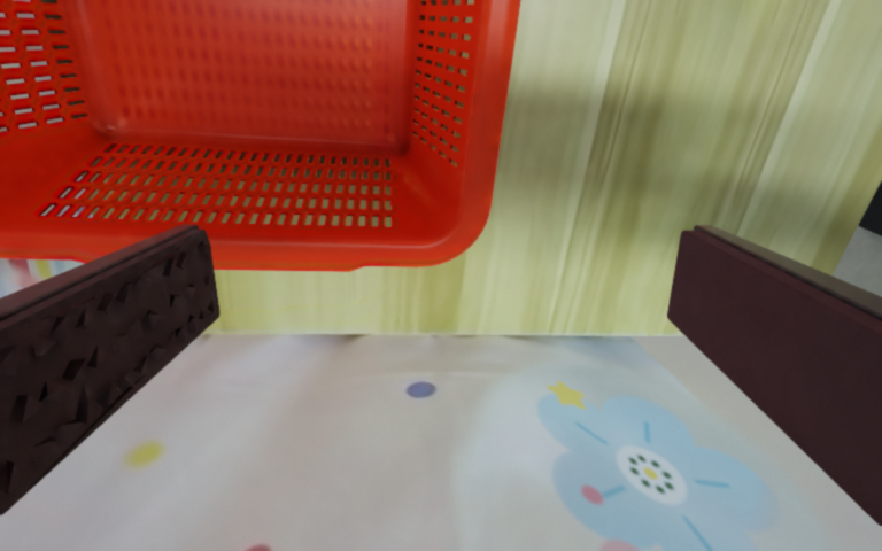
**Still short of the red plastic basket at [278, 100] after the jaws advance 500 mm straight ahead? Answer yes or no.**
No.

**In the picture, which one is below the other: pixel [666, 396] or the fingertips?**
Pixel [666, 396].

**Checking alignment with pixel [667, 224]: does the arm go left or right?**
Right.

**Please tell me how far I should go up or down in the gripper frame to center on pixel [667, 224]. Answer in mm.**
Down: 57 mm.

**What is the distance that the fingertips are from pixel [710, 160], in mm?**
345 mm.

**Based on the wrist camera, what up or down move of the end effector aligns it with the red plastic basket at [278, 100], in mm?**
Up: 36 mm.

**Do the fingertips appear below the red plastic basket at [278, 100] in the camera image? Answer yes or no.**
Yes.

